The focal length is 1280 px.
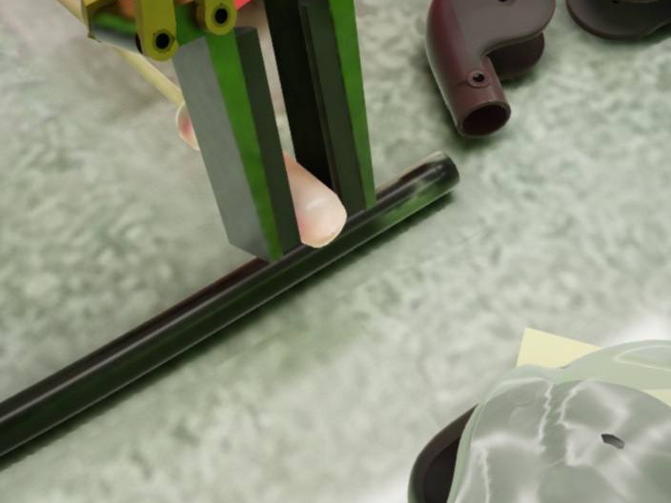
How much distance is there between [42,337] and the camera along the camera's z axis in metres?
0.419

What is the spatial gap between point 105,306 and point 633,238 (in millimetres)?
186

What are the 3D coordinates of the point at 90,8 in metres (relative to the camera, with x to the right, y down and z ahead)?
(-0.064, -0.063, 0.332)

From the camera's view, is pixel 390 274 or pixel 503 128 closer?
pixel 390 274

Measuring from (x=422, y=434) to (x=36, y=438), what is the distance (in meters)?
0.122

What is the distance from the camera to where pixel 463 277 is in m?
0.441

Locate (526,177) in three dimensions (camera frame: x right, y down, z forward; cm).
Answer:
(7.0, -2.7, 46.6)

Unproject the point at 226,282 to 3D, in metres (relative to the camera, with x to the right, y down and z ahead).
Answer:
(-0.036, 0.010, 0.417)

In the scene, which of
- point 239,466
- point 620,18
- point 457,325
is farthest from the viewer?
point 620,18

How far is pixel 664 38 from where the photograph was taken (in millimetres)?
507

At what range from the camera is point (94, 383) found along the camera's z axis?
0.397 metres

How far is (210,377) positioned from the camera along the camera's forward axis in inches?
16.32

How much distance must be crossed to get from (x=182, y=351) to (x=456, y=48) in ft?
0.494

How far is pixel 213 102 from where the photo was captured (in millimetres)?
346

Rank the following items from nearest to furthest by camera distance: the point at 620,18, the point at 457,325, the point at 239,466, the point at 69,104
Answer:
the point at 239,466
the point at 457,325
the point at 69,104
the point at 620,18

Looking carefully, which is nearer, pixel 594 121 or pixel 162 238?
pixel 162 238

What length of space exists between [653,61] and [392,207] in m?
0.135

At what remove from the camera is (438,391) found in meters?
0.416

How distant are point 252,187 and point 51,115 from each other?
0.143 meters

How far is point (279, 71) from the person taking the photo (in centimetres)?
37.6

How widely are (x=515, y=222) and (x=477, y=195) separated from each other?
0.056 ft

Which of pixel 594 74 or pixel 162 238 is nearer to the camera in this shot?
pixel 162 238

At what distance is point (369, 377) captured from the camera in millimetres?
418
